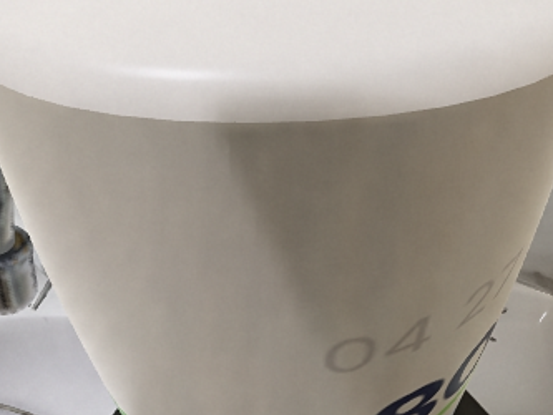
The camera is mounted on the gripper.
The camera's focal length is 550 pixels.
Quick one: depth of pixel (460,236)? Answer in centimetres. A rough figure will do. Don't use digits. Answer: Three centimetres.
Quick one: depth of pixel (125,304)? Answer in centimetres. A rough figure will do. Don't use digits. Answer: Three centimetres.
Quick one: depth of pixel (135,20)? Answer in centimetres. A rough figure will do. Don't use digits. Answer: Two centimetres.
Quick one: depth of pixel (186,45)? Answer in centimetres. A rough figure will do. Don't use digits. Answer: Two centimetres.
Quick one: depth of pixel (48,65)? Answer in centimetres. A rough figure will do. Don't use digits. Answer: Two centimetres.
